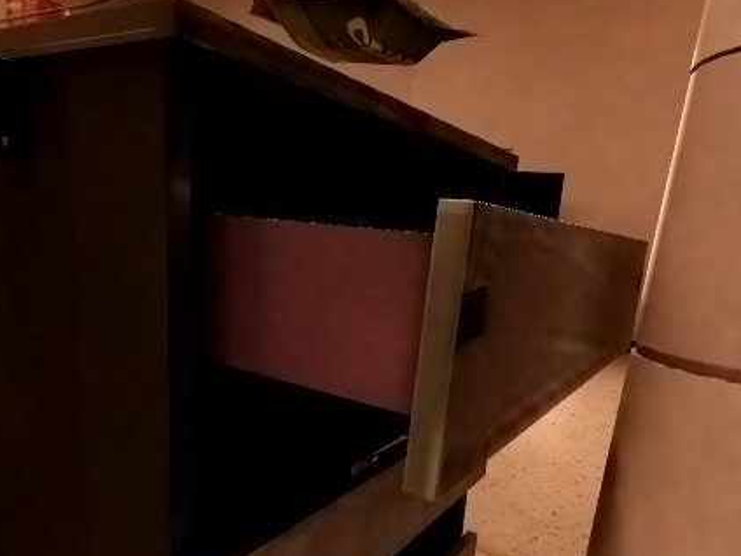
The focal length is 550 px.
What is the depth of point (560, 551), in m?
1.377
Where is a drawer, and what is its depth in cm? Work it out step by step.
Position in the image: (490, 294)
Edge pixels: (419, 231), (423, 499)
Size in pixels = √((423 − 419)² + (499 − 231)²) = 268 px
True size ≈ 14.9 cm
Depth = focal length × true size / size in pixels = 550 × 14.9 / 268 = 30.6 cm
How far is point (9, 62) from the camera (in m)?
0.421
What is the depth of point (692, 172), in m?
0.400
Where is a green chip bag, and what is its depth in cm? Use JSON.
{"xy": [346, 13], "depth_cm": 49.7}
